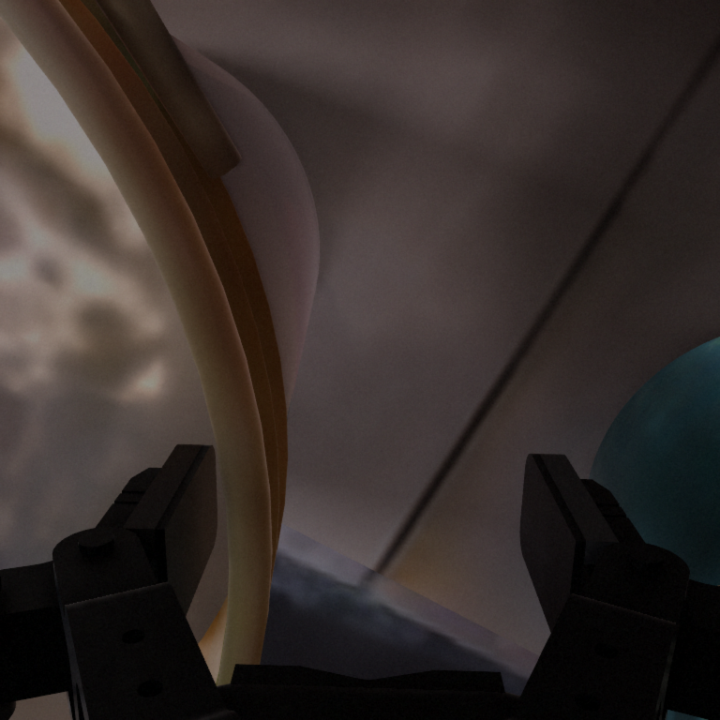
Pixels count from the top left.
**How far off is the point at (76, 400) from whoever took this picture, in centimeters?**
Depth: 20.6 cm.

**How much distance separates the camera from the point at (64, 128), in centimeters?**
Looks like 18.2 cm.

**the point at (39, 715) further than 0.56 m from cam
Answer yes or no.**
No.

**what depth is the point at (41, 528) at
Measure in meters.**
Its depth is about 0.215 m.

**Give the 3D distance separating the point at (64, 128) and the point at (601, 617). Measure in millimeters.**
Around 160 mm, point to point.

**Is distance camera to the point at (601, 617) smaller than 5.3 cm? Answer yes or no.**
No.

